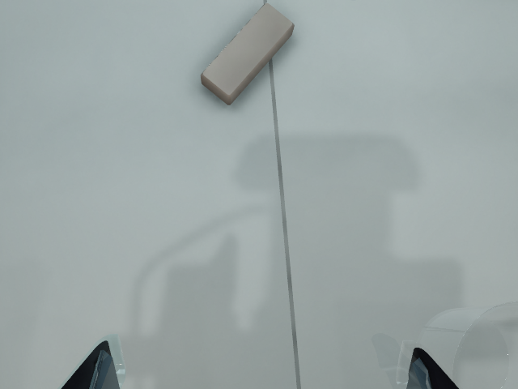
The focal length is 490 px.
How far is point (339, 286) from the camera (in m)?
0.235
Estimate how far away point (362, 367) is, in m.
0.230
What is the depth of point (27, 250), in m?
0.227
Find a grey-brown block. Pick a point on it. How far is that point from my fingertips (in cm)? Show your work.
Where the fingertips would meet: pixel (245, 366), depth: about 9.7 cm
Grey-brown block: pixel (242, 61), depth: about 23.8 cm
Ahead = object depth - fingertip depth = 23.8 - 9.7 = 14.1 cm
Right of the fingertips: about -0.5 cm
Down from the fingertips: about -9.8 cm
Distance = sqrt(ahead^2 + right^2 + down^2) = sqrt(14.1^2 + (-0.5)^2 + (-9.8)^2) = 17.2 cm
